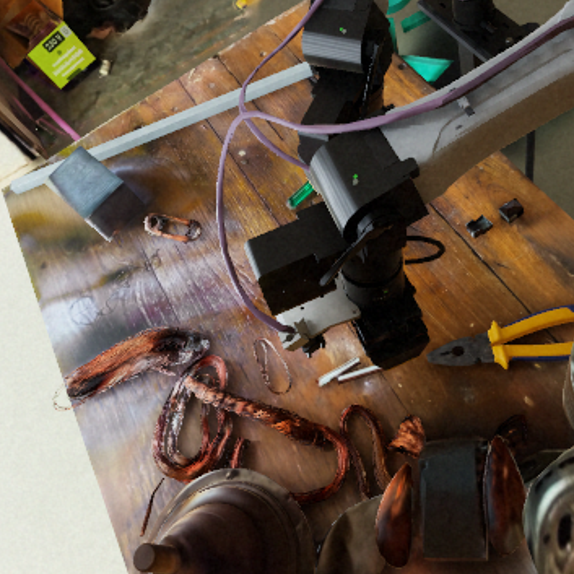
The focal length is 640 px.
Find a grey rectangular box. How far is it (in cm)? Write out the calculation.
Position in the image: (104, 202)
Endpoints: (62, 162), (128, 222)
Size in pixels = sqrt((128 - 62)^2 + (222 - 162)^2) = 89 px
Real size ≈ 14.7 cm
Distance from the camera = focal length * real size / size in pixels = 640 * 14.7 / 89 = 105.7 cm
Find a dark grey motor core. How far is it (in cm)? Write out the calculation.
Position in the image: (470, 482)
Endpoints: (455, 560), (457, 437)
Size in pixels = sqrt((457 - 455)^2 + (560 - 437)^2) = 123 px
Real size ≈ 12.5 cm
Distance from the camera = focal length * real size / size in pixels = 640 * 12.5 / 123 = 65.0 cm
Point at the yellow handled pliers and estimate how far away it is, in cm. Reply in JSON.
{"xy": [491, 350], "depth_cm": 75.1}
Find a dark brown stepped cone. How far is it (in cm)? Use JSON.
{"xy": [221, 552], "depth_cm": 61.2}
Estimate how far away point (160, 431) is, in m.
0.808
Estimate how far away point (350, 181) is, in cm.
45.4
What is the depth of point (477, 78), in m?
0.438
